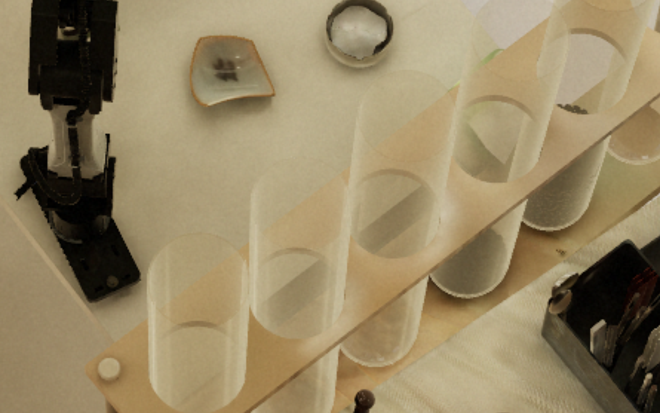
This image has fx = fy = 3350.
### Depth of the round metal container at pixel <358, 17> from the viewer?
about 4.07 m

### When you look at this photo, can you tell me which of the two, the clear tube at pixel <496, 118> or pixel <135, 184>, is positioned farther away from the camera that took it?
pixel <135, 184>

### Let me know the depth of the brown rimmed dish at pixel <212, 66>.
about 4.03 m

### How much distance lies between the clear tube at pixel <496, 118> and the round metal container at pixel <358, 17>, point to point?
about 0.68 m

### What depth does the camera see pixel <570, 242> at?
about 3.95 m

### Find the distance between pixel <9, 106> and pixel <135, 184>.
about 0.18 m

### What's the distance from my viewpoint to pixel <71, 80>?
about 3.58 m

